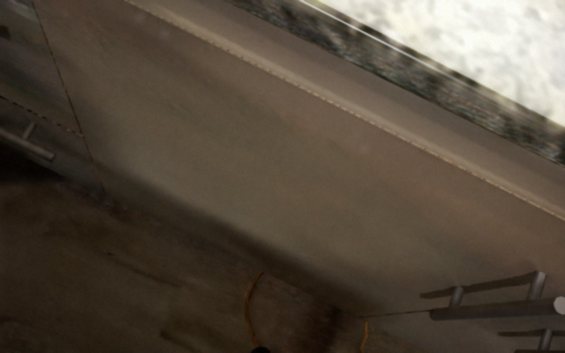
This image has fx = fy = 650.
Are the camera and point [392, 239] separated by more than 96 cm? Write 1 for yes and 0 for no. 0
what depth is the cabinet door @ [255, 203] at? About 59.7 cm.
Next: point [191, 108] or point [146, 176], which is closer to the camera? Point [191, 108] is closest.
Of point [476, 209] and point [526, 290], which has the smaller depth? It's point [476, 209].
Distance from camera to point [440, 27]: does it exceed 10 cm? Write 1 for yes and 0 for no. 1
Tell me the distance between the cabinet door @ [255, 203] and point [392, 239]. Around 14.1 cm.
